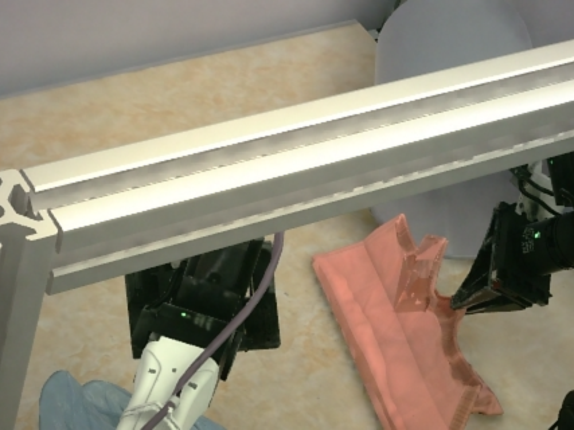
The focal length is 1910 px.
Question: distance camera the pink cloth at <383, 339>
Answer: 2.14 m.

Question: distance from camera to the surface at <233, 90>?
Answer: 2.44 m.

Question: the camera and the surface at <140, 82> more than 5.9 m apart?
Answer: No.

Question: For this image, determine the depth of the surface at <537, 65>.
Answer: 0.93 m.

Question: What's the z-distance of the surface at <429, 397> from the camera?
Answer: 2.06 m.

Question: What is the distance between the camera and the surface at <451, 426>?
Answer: 2.03 m.

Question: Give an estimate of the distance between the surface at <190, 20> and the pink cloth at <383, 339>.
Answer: 0.54 m.

